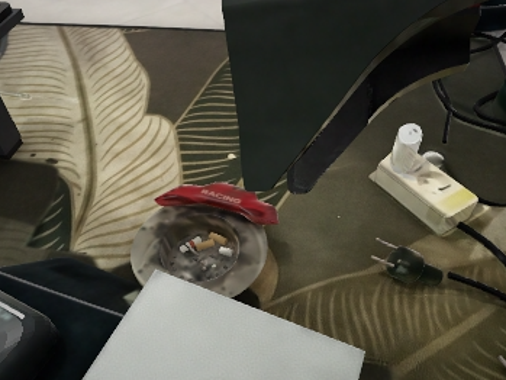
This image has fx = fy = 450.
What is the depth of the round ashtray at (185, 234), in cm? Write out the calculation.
True size ≈ 14.0 cm
Opposite edges: (139, 228), (268, 246)
Apparent size = √((268 − 139)² + (246 − 228)²) = 130 px
Distance = focal length × true size / apparent size = 450 × 14.0 / 130 = 48.5 cm
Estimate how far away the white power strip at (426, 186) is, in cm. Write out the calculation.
True size ≈ 6.4 cm
Opposite edges: (408, 211), (439, 169)
Apparent size = √((439 − 408)² + (211 − 169)²) = 52 px
Distance = focal length × true size / apparent size = 450 × 6.4 / 52 = 55.4 cm
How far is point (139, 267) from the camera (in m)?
0.45
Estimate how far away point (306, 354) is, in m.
0.22
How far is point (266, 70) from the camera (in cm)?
17.6
